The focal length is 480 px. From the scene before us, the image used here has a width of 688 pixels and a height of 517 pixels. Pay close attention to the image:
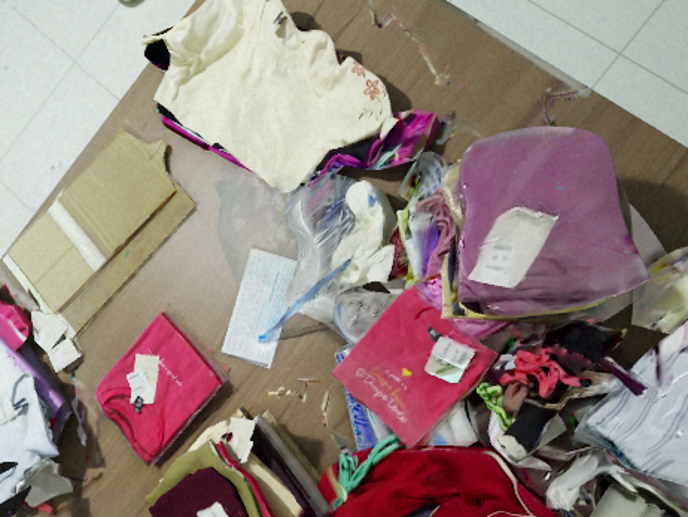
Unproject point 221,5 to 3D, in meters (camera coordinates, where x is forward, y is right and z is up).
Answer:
(0.968, -0.242, 0.500)

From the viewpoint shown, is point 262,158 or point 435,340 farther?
point 262,158

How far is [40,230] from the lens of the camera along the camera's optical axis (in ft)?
3.487

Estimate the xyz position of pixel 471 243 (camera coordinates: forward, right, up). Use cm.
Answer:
(68.1, 18.3, 2.1)

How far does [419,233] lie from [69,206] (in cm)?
76.8

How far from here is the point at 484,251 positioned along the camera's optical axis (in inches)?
26.62

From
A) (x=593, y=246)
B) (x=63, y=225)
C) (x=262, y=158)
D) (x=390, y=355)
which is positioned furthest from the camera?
(x=63, y=225)

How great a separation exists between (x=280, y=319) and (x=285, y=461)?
25.0cm

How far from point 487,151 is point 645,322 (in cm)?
35.0

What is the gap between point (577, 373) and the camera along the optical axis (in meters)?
0.694

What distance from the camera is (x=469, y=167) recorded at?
71.2 centimetres

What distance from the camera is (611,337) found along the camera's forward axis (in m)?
0.676

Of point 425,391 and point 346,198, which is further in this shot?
point 346,198

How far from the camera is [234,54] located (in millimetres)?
988

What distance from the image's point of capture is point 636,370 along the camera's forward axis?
0.687m

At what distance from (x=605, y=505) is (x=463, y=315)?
315 millimetres

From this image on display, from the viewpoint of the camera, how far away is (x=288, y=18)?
91.7 centimetres
